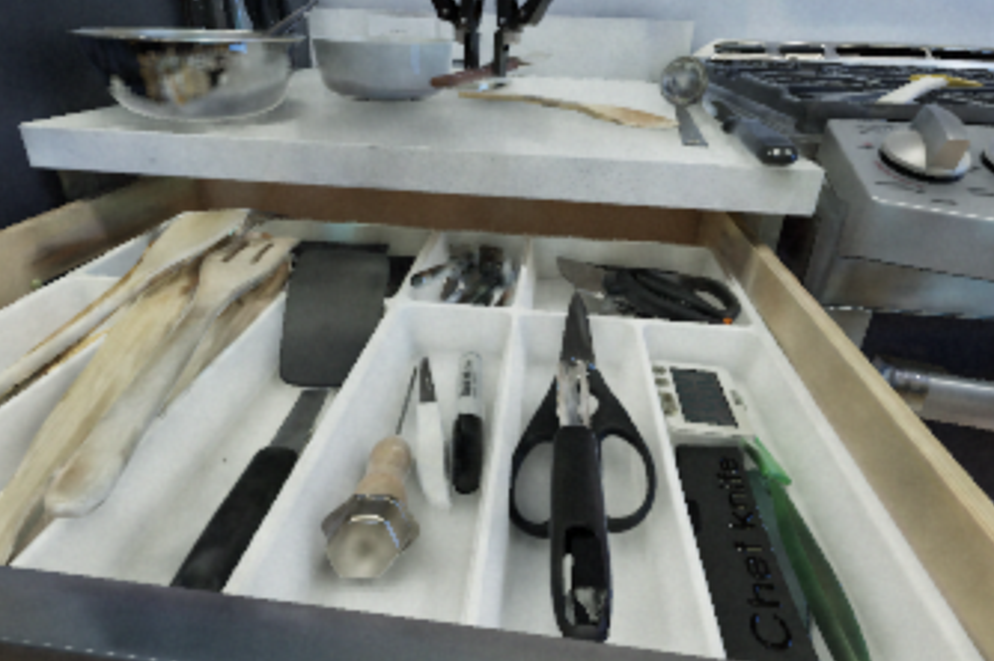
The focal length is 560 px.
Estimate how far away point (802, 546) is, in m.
0.28
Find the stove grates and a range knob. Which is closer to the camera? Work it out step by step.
Stove grates: at (974, 111), depth ≈ 44.6 cm
Range knob: at (927, 156), depth ≈ 37.8 cm
Comparison: 37.8 < 44.6
Closer to the camera: range knob
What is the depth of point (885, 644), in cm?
24.3
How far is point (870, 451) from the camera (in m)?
0.28
